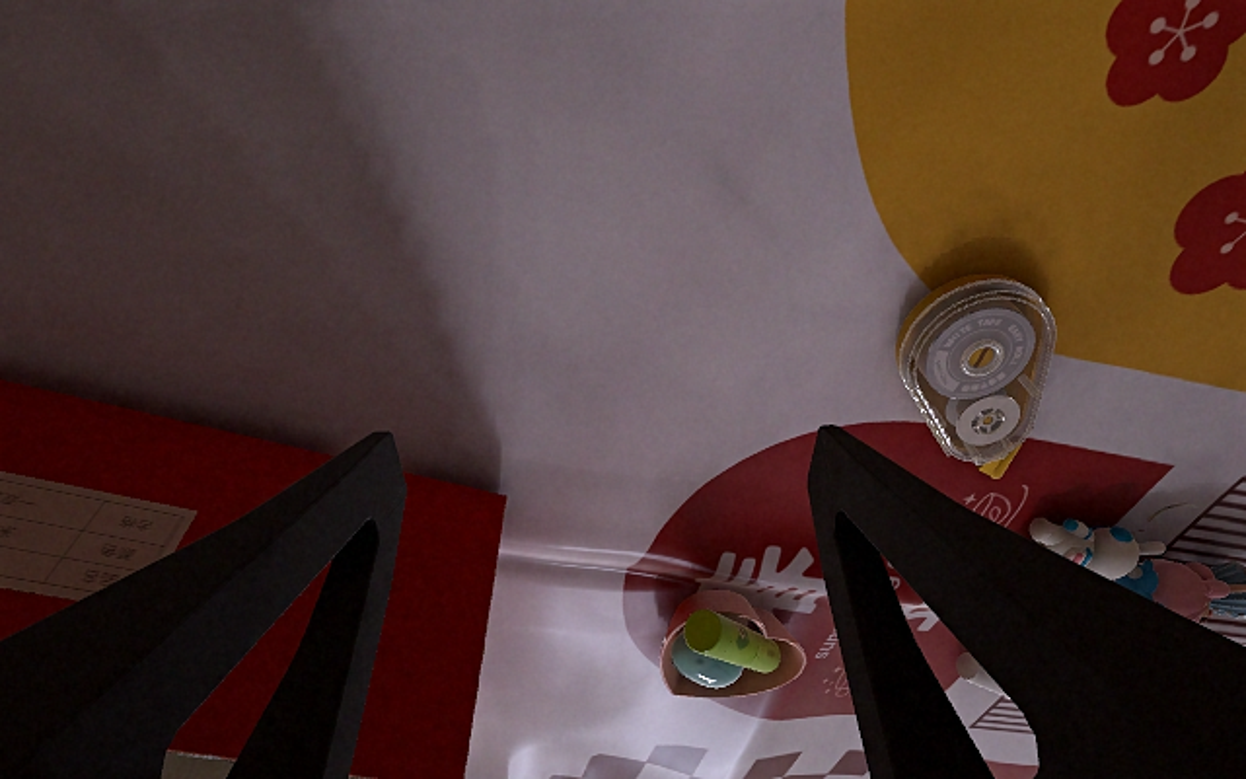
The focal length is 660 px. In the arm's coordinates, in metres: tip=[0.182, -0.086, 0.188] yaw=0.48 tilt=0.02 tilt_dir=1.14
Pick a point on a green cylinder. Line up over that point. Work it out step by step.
Green cylinder: at (709, 628)
Going straight down, the gripper lands at: (602, 217)
Offset right in the image ≈ 0.041 m
Offset up in the image ≈ -0.162 m
Image right, in the arm's axes = (cos(yaw), sin(yaw)) = (cos(0.48), sin(0.48)) = (0.887, 0.462)
Image up, in the arm's axes = (-sin(yaw), cos(yaw)) = (-0.462, 0.887)
Move = offset right × image right + offset up × image up = 0.041 × (0.887, 0.462) + (-0.162) × (-0.462, 0.887) = (0.111, -0.125) m
New position = tip + move = (0.182, -0.086) + (0.111, -0.125) = (0.293, -0.211) m
Length of the move = √(0.111² + (-0.125)²) = 0.167 m
Already lined up (within 0.02 m)? 0.167 ≥ 0.02, so no
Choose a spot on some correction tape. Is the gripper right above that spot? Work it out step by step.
Correction tape: at (966, 386)
Going straight down, the gripper lands at: (602, 217)
Offset right in the image ≈ 0.125 m
Offset up in the image ≈ -0.057 m
Image right, in the arm's axes = (cos(yaw), sin(yaw)) = (cos(0.48), sin(0.48)) = (0.887, 0.462)
Image up, in the arm's axes = (-sin(yaw), cos(yaw)) = (-0.462, 0.887)
Move = offset right × image right + offset up × image up = 0.125 × (0.887, 0.462) + (-0.057) × (-0.462, 0.887) = (0.137, 0.007) m
New position = tip + move = (0.182, -0.086) + (0.137, 0.007) = (0.319, -0.079) m
Length of the move = √(0.137² + 0.007²) = 0.137 m
Lined up (within 0.02 m)? 0.137 ≥ 0.02, so no
